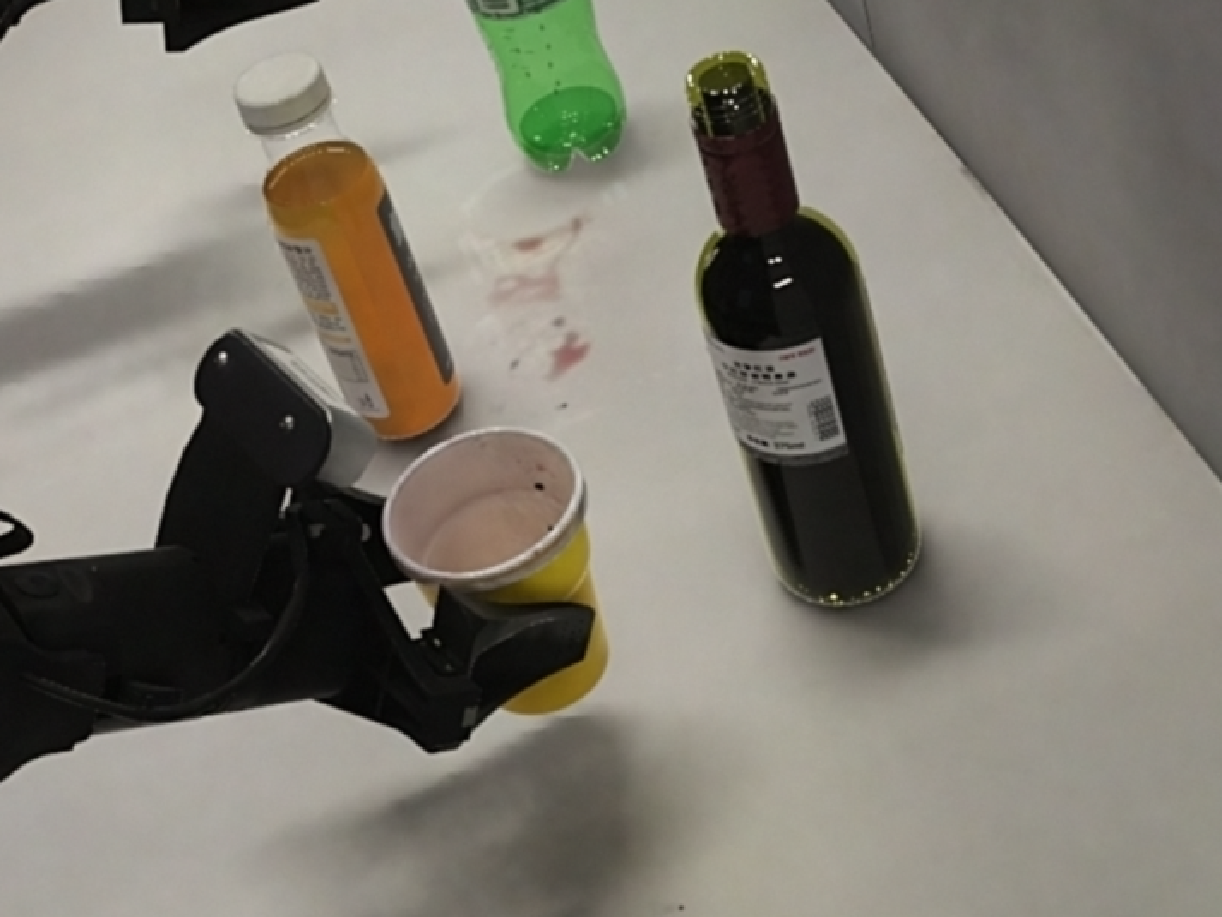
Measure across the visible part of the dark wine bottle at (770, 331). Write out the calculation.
True size ≈ 6.0 cm
Opposite edges: (706, 348), (870, 307)
Size in pixels = sqrt((870 - 706)^2 + (348 - 307)^2) = 169 px
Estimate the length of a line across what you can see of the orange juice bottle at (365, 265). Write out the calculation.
True size ≈ 5.3 cm
Opposite edges: (298, 293), (409, 247)
Size in pixels = sqrt((409 - 298)^2 + (293 - 247)^2) = 120 px
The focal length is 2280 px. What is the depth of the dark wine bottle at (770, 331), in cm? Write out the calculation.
Distance = focal length * true size / size in pixels = 2280 * 6.0 / 169 = 80.9 cm
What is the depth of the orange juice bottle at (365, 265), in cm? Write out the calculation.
Distance = focal length * true size / size in pixels = 2280 * 5.3 / 120 = 100.7 cm
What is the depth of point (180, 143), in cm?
129.6
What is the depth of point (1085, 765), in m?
0.809
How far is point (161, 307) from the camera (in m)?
1.179
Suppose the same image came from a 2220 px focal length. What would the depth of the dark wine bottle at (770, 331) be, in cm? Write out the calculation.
Distance = focal length * true size / size in pixels = 2220 * 6.0 / 169 = 78.8 cm
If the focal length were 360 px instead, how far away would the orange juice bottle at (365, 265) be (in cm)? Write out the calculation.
Distance = focal length * true size / size in pixels = 360 * 5.3 / 120 = 15.9 cm
